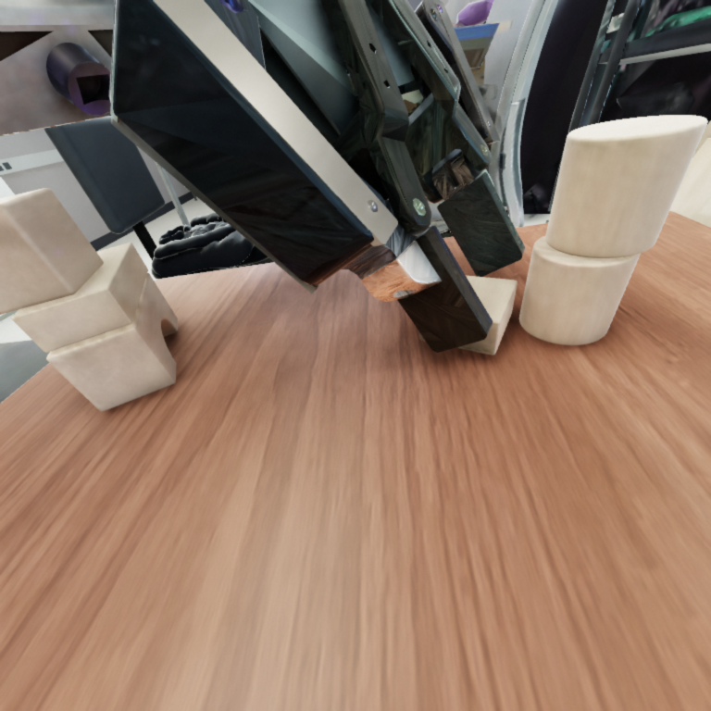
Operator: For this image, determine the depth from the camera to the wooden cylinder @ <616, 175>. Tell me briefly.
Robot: The scene depth at the wooden cylinder @ <616, 175> is 0.079 m.
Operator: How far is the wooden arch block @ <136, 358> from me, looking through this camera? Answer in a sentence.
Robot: The distance from the camera to the wooden arch block @ <136, 358> comes out to 0.119 m.
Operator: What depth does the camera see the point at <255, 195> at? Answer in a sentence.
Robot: The photo places the point at <255, 195> at a depth of 0.069 m.
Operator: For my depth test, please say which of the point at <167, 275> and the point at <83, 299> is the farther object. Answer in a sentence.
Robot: For the point at <167, 275> versus the point at <83, 299>, the deeper object is the point at <167, 275>.
